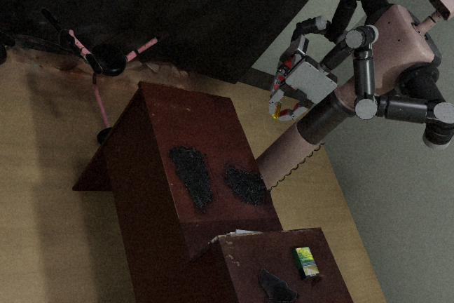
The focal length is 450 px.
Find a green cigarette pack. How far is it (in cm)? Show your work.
Location: (300, 259)
Opposite edges: (299, 248), (311, 278)
Apparent span = √((311 − 299)² + (278 − 248)²) = 32 px
Physical span ≈ 9.7 cm
Distance = focal length × physical span ÷ apparent span = 450 × 9.7 ÷ 32 = 136.4 cm
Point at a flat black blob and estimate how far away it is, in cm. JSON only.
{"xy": [273, 288], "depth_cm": 127.5}
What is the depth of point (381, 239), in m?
3.228
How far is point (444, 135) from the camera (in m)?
1.507
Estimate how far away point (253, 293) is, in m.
1.238
